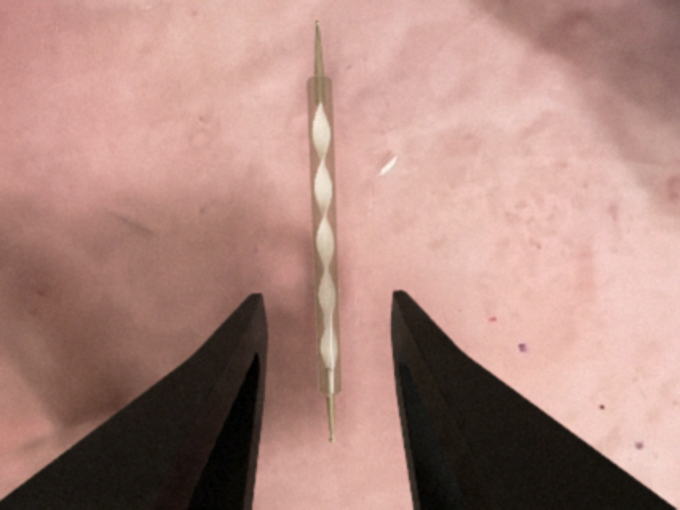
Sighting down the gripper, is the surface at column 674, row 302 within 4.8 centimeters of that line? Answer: No
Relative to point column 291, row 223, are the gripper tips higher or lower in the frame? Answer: Lower
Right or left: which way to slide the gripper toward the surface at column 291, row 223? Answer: Left
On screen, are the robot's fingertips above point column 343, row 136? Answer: No
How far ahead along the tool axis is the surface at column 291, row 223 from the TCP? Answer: About 3.7 centimeters
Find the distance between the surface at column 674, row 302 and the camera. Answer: About 14.4 centimeters
